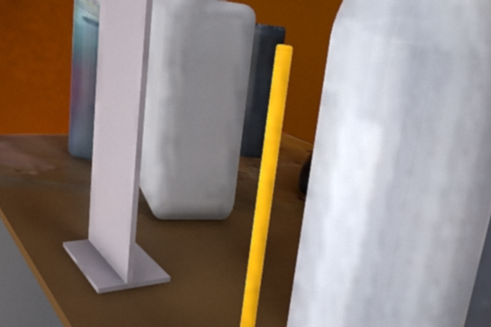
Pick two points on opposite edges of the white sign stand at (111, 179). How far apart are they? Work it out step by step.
Real span ≈ 15.3 cm
Edges: (100, 6), (118, 289)
Span in the image = √((118 − 100)² + (289 − 6)²) = 284 px
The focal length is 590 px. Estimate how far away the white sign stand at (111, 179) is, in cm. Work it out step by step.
Distance from the camera = focal length × real span / span in the image = 590 × 15.3 / 284 = 31.8 cm
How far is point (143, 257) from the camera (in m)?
0.343
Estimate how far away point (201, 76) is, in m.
0.388
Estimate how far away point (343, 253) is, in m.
0.148
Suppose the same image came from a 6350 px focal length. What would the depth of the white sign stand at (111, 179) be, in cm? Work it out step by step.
Distance from the camera = focal length × real span / span in the image = 6350 × 15.3 / 284 = 342.1 cm
